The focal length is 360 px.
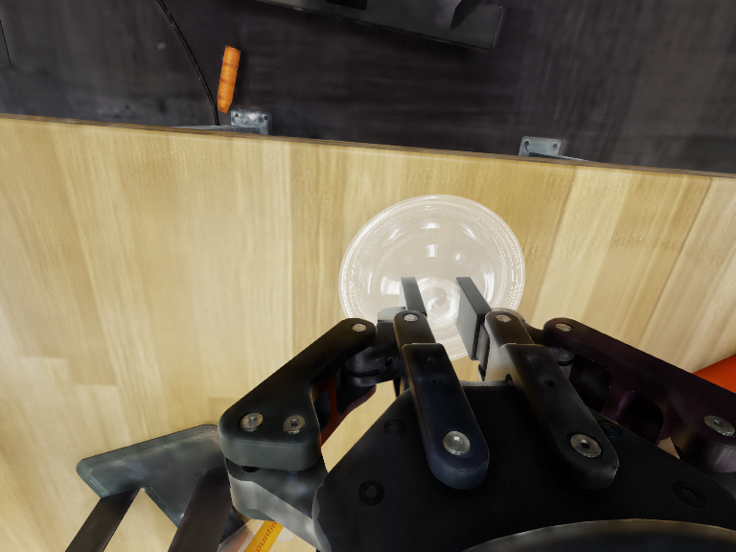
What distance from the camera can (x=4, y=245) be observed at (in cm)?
18.3

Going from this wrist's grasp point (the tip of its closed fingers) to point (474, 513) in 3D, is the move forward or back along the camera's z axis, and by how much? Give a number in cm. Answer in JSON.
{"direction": "back", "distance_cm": 10.6}

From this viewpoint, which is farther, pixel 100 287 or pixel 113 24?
pixel 113 24

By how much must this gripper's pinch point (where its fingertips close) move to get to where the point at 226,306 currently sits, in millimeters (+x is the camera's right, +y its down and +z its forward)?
(-110, 7, 25)

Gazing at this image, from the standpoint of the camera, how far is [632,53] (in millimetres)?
781

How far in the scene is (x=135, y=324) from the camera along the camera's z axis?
0.661 ft

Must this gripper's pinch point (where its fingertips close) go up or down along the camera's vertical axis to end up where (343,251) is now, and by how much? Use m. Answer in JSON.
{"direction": "up", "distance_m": 0.022}

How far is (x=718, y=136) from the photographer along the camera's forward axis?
0.848 m

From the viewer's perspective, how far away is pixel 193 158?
166 mm

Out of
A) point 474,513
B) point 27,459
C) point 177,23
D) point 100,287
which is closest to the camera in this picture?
point 474,513

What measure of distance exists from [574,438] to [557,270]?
133 mm

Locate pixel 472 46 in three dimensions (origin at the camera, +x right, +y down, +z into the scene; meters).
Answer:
(0.212, -0.465, 0.721)

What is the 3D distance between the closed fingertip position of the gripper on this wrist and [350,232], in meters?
0.052

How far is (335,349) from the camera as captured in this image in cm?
10.7

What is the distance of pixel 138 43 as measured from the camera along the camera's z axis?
0.778 m

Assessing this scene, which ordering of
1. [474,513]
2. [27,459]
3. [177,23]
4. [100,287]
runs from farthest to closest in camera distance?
1. [177,23]
2. [27,459]
3. [100,287]
4. [474,513]

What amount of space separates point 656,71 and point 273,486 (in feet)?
3.610

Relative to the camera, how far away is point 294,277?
0.190 meters

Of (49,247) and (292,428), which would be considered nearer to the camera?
(292,428)

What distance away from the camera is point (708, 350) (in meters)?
0.207

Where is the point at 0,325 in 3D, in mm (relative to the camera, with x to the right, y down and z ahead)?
(-209, 28, 202)

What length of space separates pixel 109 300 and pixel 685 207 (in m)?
0.301

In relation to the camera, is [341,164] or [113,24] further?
[113,24]

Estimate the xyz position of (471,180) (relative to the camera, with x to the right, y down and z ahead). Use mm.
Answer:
(49, -45, 169)

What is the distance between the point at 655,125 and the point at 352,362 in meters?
1.061

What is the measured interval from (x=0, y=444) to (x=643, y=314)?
412 millimetres

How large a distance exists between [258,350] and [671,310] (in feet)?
0.765
